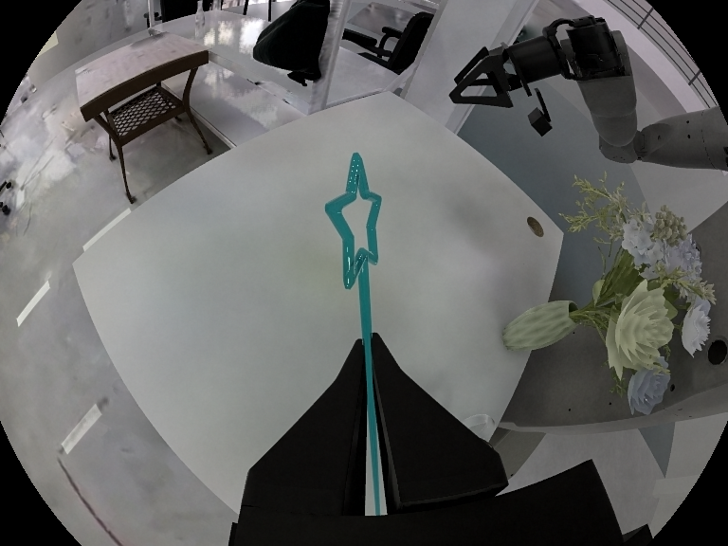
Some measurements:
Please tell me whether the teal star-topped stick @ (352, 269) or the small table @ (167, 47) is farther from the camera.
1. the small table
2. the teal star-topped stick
1
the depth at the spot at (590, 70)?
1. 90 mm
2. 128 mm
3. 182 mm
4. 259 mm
3
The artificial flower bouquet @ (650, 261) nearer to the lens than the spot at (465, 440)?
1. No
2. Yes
1
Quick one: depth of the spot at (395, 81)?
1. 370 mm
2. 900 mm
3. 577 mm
2
